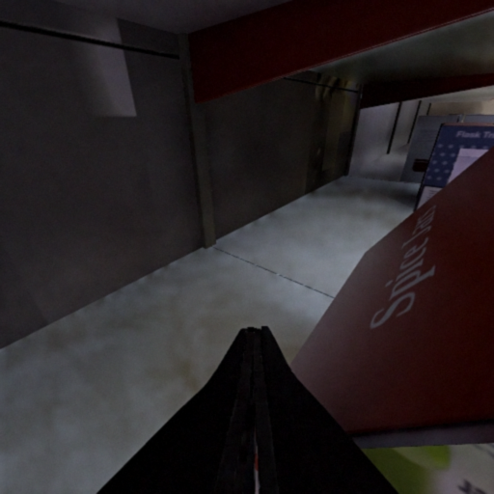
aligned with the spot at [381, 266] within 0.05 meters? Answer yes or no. no
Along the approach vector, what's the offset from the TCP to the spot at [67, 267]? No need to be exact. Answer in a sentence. That'd be 0.21 meters.
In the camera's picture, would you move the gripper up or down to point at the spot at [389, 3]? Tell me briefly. Up from the camera's view.
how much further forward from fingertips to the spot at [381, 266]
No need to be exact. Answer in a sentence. The spot at [381, 266] is 0.07 meters ahead.
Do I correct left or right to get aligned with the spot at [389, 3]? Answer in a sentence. Pretty sure it's right.
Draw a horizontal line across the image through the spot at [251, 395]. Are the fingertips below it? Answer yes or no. No.
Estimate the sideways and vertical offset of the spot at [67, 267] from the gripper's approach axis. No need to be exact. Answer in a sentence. You'd move 0.26 meters to the left and 0.09 meters down.
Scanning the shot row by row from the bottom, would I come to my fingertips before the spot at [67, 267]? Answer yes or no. Yes.
